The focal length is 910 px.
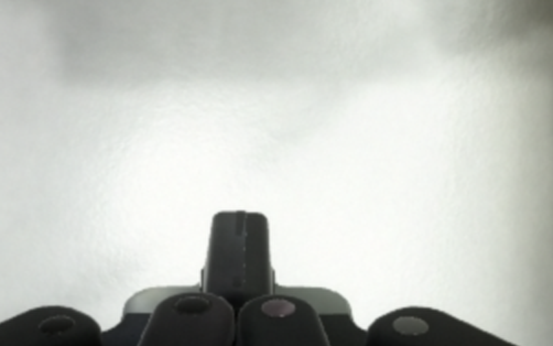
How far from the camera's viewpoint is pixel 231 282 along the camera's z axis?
0.468 feet

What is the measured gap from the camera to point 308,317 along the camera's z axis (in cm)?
12.8

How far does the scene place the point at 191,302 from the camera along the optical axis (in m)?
0.129

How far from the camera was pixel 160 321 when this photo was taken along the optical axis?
4.94 inches

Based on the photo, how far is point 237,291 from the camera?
140 mm

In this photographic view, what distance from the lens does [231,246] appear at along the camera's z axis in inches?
6.12

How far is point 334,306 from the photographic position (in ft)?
0.465
